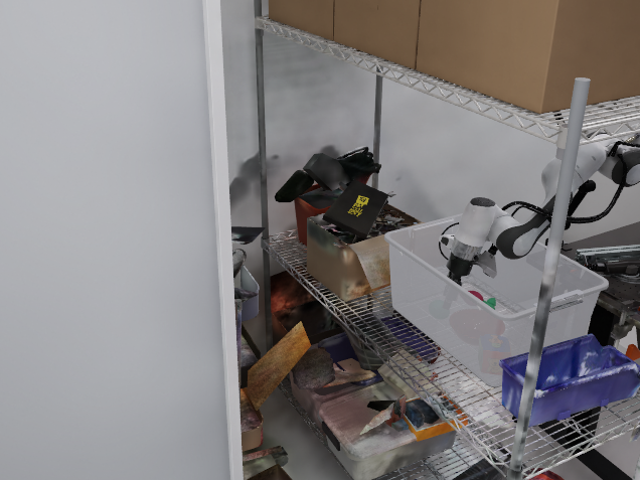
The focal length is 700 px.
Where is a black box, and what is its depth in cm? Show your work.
Location: (365, 205)
Edges: (337, 198), (377, 218)
Span in the image = √((377 − 337)² + (218 − 198)²) = 45 px
Physical span ≈ 14.8 cm
Distance from the camera = focal length × physical span ÷ span in the image = 700 × 14.8 ÷ 45 = 230.2 cm
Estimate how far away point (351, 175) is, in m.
2.598
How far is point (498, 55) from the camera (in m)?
1.424
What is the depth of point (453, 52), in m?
1.545
